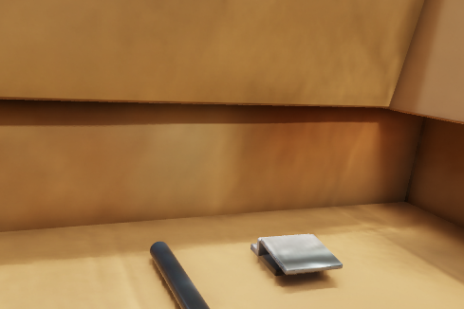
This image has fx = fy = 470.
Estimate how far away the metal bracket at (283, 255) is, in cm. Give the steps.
True size ≈ 3.9 cm
Opposite edges: (258, 257), (330, 252)
Size in pixels = √((330 - 258)² + (257 - 252)²) = 72 px
Depth = focal length · true size / size in pixels = 470 · 3.9 / 72 = 25.5 cm
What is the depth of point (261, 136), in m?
0.308
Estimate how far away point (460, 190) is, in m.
0.335
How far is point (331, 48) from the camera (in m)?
0.298
